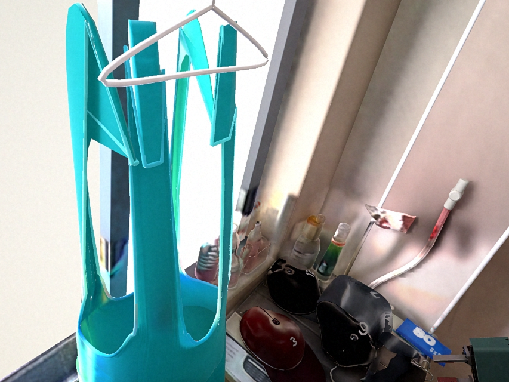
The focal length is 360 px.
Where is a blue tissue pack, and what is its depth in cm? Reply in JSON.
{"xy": [427, 341], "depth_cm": 100.2}
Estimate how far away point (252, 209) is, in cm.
112.9
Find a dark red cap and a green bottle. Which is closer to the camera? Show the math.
Dark red cap: at (292, 359), depth ≈ 86.3 cm
Green bottle: at (323, 270), depth ≈ 113.9 cm
Comparison: 86.3 < 113.9
Answer: dark red cap
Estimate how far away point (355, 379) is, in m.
0.910
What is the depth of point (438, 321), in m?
1.004
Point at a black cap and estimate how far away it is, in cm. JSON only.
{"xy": [333, 311], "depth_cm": 96.4}
